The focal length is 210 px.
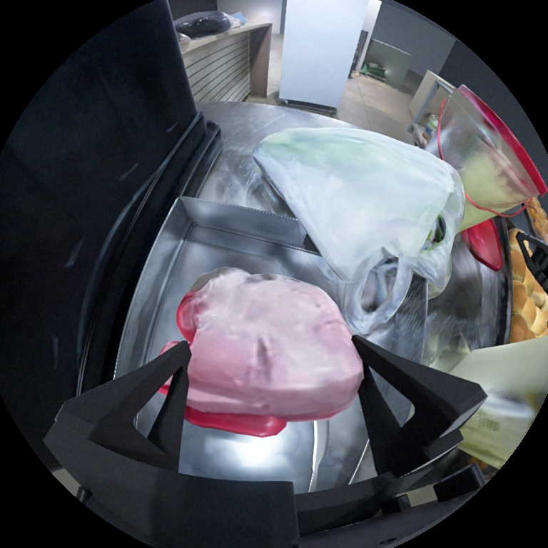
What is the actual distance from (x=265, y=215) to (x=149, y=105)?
187 millimetres

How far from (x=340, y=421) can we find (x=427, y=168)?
294mm

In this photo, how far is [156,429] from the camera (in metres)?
0.068

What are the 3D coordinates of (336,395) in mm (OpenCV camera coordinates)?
(31, 60, 86)

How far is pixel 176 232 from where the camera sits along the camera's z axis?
0.226 metres

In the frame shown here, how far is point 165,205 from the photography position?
0.230m

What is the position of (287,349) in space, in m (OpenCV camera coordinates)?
(0.007, 0.039, 0.102)

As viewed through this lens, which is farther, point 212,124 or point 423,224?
point 212,124

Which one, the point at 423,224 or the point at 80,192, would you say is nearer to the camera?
the point at 80,192

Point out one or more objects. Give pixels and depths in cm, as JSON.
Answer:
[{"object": "dark baking tray", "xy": [503, 232], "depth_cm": 28.3}, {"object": "pink packaged meat", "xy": [276, 362], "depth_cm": 9.5}, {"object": "white plastic lettuce bag", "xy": [371, 194], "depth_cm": 16.9}, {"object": "steel knife", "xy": [322, 427], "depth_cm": 18.7}]

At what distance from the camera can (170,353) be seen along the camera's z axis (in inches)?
3.26

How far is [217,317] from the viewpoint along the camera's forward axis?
13.7 cm

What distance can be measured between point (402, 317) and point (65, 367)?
378 mm

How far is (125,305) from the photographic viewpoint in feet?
0.616

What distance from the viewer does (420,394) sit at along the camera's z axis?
1.90 inches

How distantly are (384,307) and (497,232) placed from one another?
1.654 ft

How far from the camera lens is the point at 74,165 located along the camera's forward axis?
0.289 feet

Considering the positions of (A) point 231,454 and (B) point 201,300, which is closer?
(B) point 201,300
